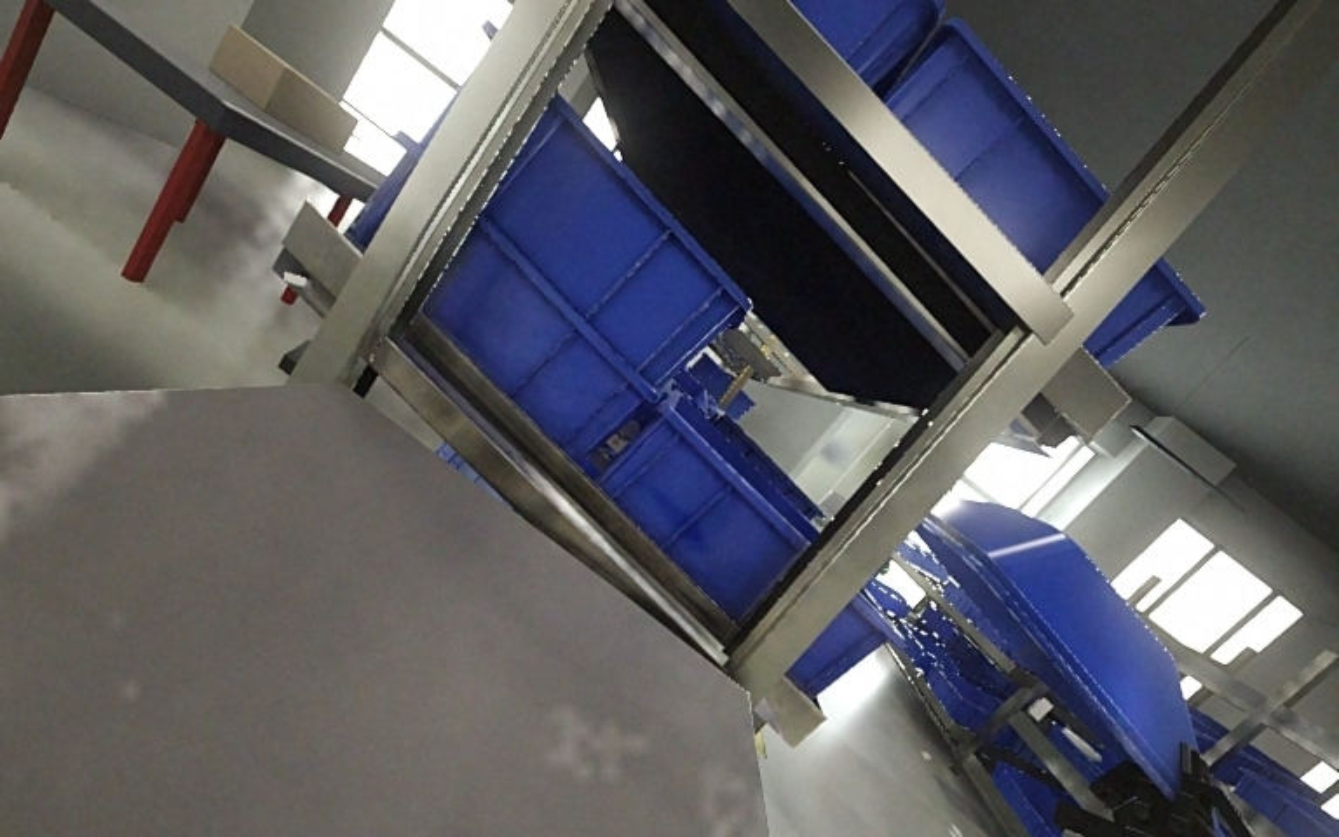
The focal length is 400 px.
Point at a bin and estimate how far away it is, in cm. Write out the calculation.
Location: (611, 265)
Endpoints: (559, 291), (657, 200)
Size in pixels = √((657 - 559)² + (291 - 200)²) = 134 px
True size ≈ 16.8 cm
Depth = focal length × true size / size in pixels = 400 × 16.8 / 134 = 50.1 cm
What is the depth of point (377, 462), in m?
0.395
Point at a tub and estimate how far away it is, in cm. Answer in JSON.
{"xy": [1039, 595], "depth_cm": 46.3}
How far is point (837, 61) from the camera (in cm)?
40.1
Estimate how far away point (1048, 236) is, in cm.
49.7
